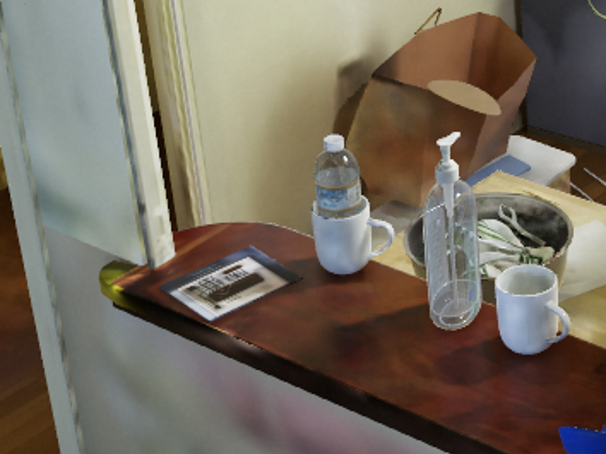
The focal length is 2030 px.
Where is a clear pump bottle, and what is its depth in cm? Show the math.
Position in the image: (461, 221)
Endpoints: (447, 183), (456, 328)
Apparent size = √((456 - 447)² + (328 - 183)²) = 145 px
Real size ≈ 20.6 cm
Distance = focal length · real size / apparent size = 2030 · 20.6 / 145 = 288.4 cm
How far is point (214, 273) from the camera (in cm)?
292.8
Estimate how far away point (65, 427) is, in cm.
327.4
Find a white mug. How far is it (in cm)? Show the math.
Position in the image: (533, 314)
Endpoints: (519, 265), (540, 351)
Apparent size = √((540 - 519)² + (351 - 265)²) = 89 px
Real size ≈ 11.9 cm
Distance = focal length · real size / apparent size = 2030 · 11.9 / 89 = 271.4 cm
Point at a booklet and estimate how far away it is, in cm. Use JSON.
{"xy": [243, 288], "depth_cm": 288.7}
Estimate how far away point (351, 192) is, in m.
2.858
